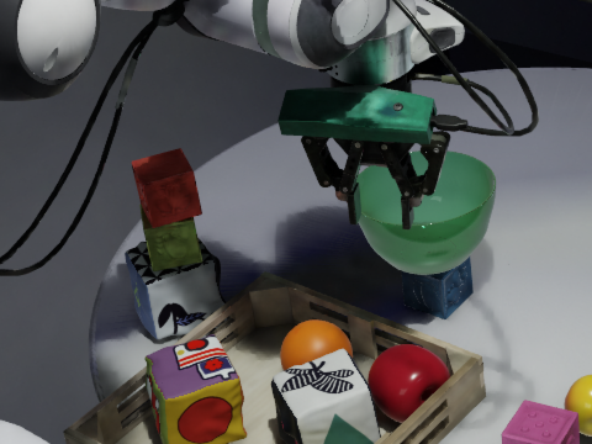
In this picture, how far from the camera is the red block @ (160, 178)? Answer: The red block @ (160, 178) has a depth from the camera of 1.65 m.
Is the surface at (35, 419) in front of the surface at (370, 119), as seen from the camera? Answer: no
distance camera the surface at (62, 373) Answer: Seen from the camera, the surface at (62, 373) lies at a depth of 2.37 m.
Say the depth of the surface at (360, 316). Answer: In camera coordinates, the surface at (360, 316) has a depth of 1.63 m.
Please tell me the depth of the surface at (148, 168) as seen from the camera. Answer: Looking through the camera, the surface at (148, 168) is about 1.67 m away.
the camera and the surface at (378, 386) more than 3 m apart? Answer: no
